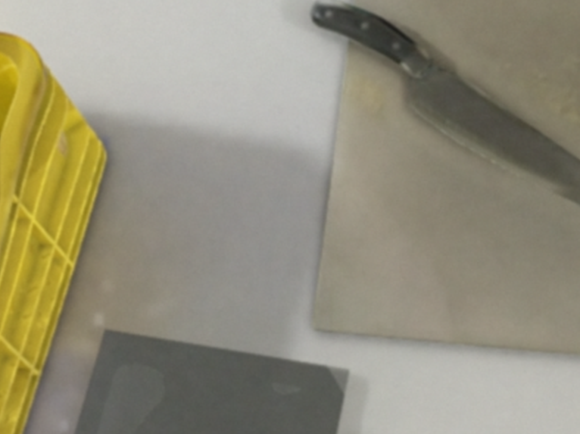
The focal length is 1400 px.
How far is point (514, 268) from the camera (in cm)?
115.2
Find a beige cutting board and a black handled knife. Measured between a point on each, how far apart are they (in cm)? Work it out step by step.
Beige cutting board: pixel (518, 34), depth ≈ 125.9 cm
Black handled knife: pixel (499, 143), depth ≈ 120.3 cm
Offset across the image ≈ 9.4 cm
Depth offset = 125.9 - 120.3 = 5.6 cm
Total distance = sqrt(offset across the image^2 + depth offset^2) = sqrt(9.4^2 + 5.6^2) = 10.9 cm
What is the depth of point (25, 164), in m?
1.037
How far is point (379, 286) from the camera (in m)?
1.146
